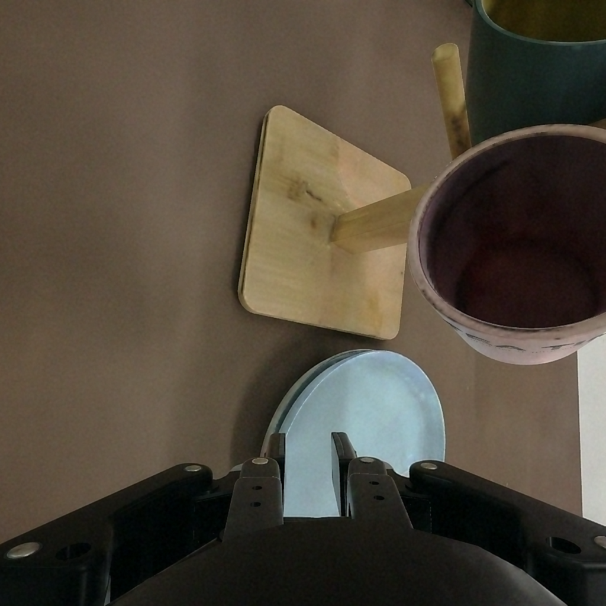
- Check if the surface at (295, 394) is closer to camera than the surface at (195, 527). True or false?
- False
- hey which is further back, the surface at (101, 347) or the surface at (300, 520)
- The surface at (101, 347) lies farther out.
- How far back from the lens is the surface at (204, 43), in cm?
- It's 26.1 cm away.
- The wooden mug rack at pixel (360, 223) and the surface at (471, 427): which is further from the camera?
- That's the surface at (471, 427).
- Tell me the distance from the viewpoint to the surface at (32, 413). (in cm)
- Approximately 19.6 cm.
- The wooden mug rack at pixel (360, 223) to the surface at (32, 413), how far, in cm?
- approx 23.2 cm
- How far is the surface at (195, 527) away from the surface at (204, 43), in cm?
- I get 29.0 cm.
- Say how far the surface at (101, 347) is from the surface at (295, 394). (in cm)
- Somewhere around 13.7 cm.
